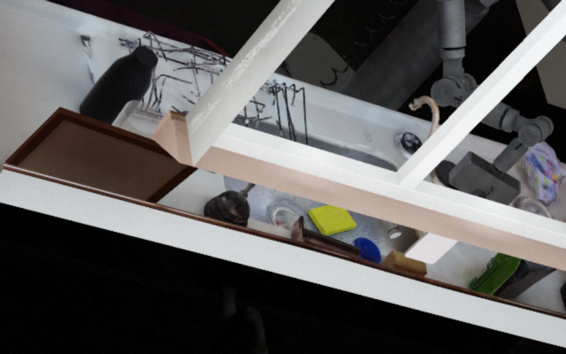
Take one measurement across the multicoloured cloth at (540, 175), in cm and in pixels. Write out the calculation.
Physical size ≈ 9.3 cm
Opposite edges: (528, 181), (561, 165)
Size in pixels = sqrt((561 - 528)^2 + (181 - 165)^2) = 37 px
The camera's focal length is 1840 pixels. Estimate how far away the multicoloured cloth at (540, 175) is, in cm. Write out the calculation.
Distance = focal length * physical size / size in pixels = 1840 * 9.3 / 37 = 462.5 cm
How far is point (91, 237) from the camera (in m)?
4.758
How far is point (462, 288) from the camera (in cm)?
426.9
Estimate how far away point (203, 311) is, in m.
4.959
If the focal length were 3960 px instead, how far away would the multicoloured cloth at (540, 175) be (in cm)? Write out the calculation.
Distance = focal length * physical size / size in pixels = 3960 * 9.3 / 37 = 995.4 cm
